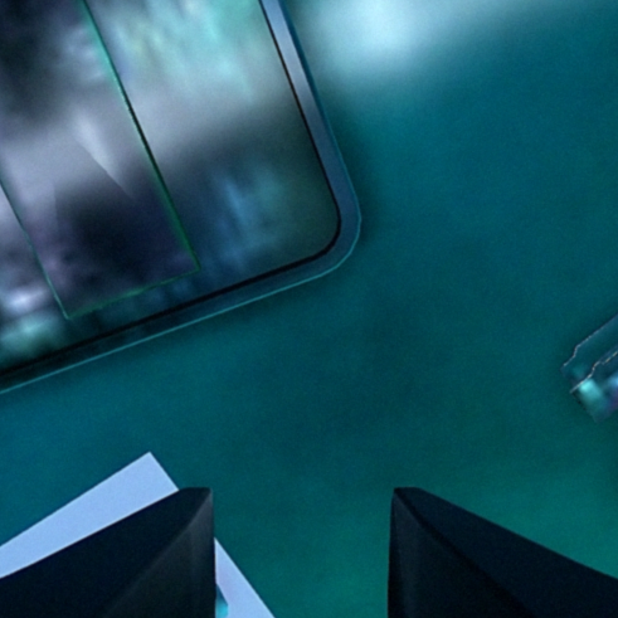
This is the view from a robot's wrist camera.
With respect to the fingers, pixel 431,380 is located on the right.
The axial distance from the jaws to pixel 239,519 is 0.045 meters.
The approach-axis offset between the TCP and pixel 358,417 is 0.045 meters.
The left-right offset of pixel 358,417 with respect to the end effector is 0.009 meters right.
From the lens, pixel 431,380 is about 0.123 meters away.
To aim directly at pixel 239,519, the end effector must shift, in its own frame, down.
